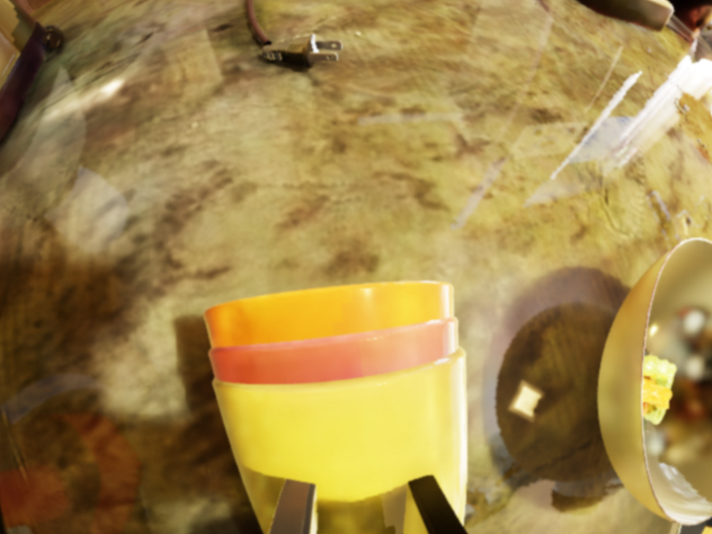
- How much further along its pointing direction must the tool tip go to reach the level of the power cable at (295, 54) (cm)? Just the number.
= 10.3
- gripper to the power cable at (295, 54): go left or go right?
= left
